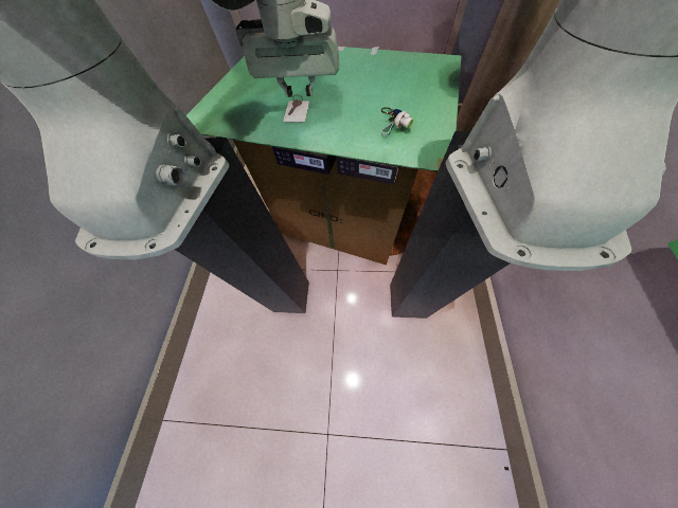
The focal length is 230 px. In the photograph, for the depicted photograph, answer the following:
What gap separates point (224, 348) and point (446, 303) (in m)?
0.865

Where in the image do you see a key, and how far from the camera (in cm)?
(299,107), 57.2 cm

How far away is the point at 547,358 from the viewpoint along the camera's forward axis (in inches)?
23.86

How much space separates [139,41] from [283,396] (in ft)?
4.266

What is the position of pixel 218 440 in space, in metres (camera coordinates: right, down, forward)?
(-0.420, 0.654, 0.792)

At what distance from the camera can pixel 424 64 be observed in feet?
2.148

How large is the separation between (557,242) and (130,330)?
3.443 ft

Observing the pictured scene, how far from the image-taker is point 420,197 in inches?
46.63

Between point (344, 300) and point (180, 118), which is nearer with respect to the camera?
point (180, 118)

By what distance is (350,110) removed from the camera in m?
0.562

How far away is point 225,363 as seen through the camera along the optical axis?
90.1 centimetres

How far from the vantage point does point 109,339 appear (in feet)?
2.179

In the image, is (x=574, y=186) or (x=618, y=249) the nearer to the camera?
(x=574, y=186)

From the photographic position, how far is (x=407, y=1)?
0.977 metres

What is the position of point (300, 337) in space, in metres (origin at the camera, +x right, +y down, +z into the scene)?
(-0.158, 0.340, 0.925)

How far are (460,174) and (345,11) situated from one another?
123.0cm

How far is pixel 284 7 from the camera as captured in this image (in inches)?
15.41

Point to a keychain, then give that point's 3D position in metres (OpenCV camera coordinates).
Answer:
(404, 122), at (0.141, -0.286, 0.492)

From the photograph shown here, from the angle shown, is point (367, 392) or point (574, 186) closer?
point (574, 186)
